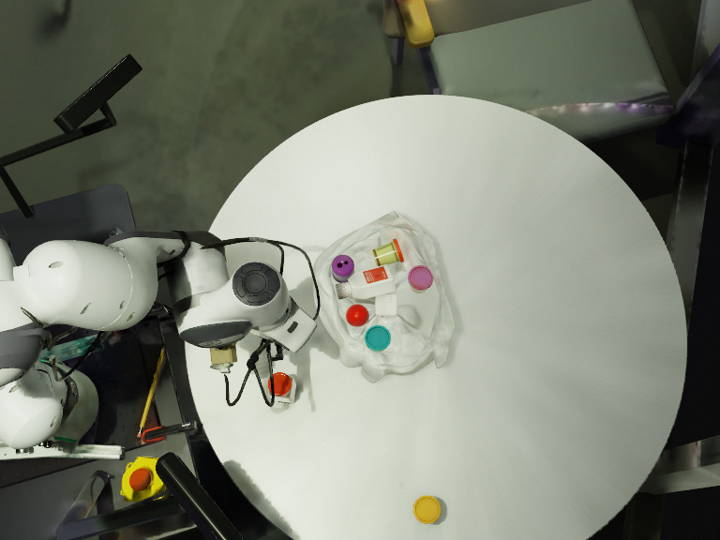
The white bottle seen at 362,285 has a depth from the camera of 1.8 meters.
The white bottle seen at 362,285 and the spot at 271,337 are 0.3 meters apart.
The camera is separated from the yellow tub seen at 386,254 by 1.8 meters.
The distance from the camera to the spot at 243,294 is 1.3 meters.
From the viewpoint of this photo, the spot at 190,275 is 1.4 meters away.
